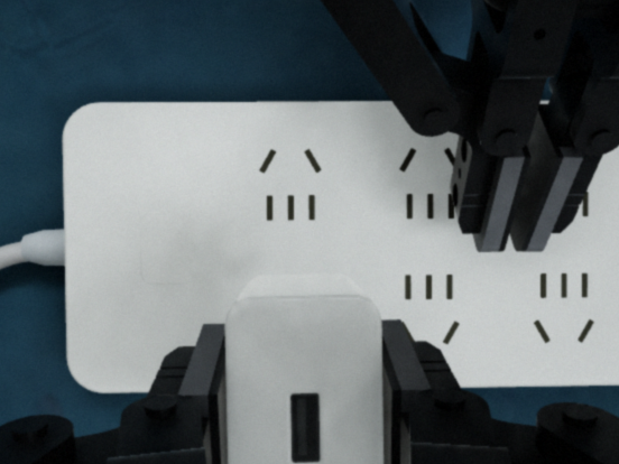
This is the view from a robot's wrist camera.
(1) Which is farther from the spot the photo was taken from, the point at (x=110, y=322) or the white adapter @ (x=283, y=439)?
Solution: point at (x=110, y=322)
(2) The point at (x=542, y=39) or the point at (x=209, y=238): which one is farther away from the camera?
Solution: point at (x=209, y=238)
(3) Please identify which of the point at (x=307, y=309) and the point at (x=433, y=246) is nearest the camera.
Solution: point at (x=307, y=309)
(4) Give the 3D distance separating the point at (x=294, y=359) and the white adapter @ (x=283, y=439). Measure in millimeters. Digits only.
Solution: 15
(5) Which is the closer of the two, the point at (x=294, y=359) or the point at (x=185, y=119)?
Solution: point at (x=294, y=359)
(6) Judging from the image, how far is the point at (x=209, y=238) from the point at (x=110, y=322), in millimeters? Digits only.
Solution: 40
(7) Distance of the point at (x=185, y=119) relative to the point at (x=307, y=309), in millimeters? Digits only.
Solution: 112
